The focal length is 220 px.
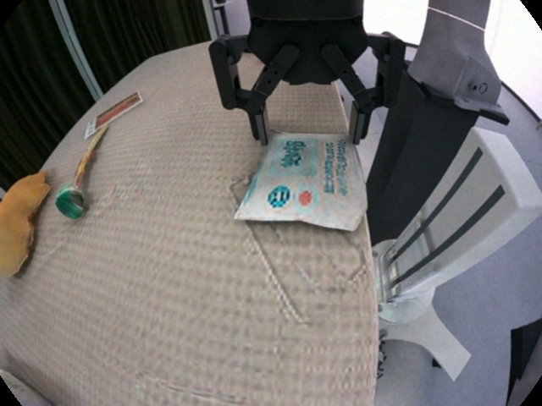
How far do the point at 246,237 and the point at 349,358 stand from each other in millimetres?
113

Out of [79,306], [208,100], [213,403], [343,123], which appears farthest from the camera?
[208,100]

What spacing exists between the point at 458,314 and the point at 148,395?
3.437 feet

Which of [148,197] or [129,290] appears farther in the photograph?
[148,197]

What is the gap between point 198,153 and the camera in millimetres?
228

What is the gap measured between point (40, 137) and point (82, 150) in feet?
1.526

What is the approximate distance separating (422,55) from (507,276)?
117.8cm

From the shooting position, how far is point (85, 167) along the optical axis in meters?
0.254

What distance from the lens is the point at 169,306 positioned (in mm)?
137

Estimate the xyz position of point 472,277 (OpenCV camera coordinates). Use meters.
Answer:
(0.909, 0.339, 0.666)

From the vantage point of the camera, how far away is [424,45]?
0.244 meters

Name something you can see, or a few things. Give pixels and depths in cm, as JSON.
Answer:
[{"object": "card", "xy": [112, 112], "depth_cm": 35.0}, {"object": "yellow plush toy", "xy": [21, 206], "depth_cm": 17.9}, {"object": "long thin toy", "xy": [71, 204], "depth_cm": 17.9}]

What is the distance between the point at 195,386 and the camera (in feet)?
0.338

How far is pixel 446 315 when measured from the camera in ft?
2.006

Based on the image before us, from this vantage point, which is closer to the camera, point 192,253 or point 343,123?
point 192,253

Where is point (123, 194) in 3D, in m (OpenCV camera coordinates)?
(-0.164, -0.010, 0.208)

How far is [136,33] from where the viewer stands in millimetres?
588

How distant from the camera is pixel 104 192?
0.214 m
